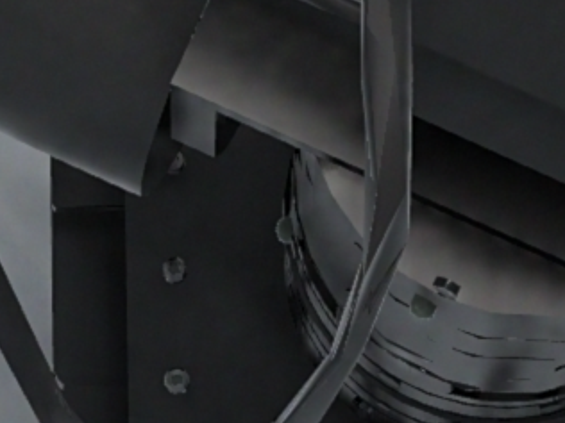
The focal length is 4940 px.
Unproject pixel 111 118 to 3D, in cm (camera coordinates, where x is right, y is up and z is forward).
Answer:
(-2.1, 1.1, 60.8)

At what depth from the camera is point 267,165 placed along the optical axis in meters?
0.706

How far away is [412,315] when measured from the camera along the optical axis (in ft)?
2.015

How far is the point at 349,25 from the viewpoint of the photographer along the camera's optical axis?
596mm

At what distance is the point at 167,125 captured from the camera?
0.617m

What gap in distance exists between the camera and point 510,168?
0.595m

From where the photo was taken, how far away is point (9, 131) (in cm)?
62.2

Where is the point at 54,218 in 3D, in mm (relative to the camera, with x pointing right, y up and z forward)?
(-33, -1, 724)

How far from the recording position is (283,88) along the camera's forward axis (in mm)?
596

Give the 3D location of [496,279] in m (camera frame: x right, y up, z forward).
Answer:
(0.026, -0.008, 0.596)

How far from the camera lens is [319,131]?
23.45 inches

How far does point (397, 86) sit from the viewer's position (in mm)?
496

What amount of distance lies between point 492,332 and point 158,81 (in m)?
0.051
